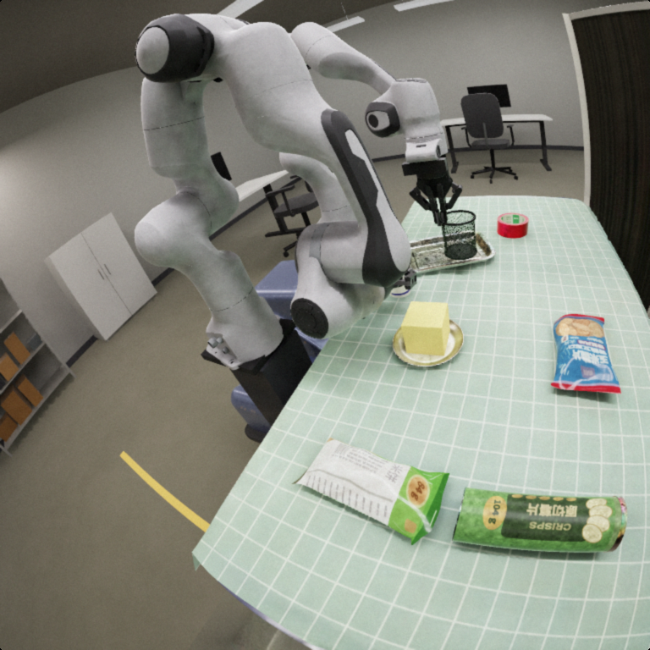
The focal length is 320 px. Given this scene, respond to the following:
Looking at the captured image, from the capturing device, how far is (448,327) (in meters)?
0.562

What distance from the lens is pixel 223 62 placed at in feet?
0.941

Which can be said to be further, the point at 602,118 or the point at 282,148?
the point at 602,118

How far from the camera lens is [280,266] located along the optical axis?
3.324 ft

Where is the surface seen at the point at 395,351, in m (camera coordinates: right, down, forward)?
(0.132, 0.050, 0.580)

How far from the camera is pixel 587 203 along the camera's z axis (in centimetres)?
105.4

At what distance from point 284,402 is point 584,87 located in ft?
5.517

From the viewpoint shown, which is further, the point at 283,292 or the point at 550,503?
the point at 283,292

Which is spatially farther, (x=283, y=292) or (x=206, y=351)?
(x=283, y=292)

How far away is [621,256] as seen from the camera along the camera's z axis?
3.048 feet

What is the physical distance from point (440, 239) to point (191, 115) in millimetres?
737

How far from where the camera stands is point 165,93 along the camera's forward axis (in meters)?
0.346

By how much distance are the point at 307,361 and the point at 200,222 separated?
1.449ft

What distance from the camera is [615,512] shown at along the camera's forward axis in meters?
0.191

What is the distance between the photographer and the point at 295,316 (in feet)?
1.559

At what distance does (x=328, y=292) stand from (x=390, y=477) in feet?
0.891

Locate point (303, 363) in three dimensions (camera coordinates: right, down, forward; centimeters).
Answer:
(-5.5, 9.7, 79.4)

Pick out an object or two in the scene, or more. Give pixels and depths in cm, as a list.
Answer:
- black mesh pen holder [471,250]: 70.3 cm
- red tape roll [505,224]: 77.2 cm
- green white packet [384,489]: 35.0 cm
- metal plate [399,349]: 59.2 cm
- yellow cube [432,334]: 52.3 cm
- green chips can [509,509]: 25.6 cm
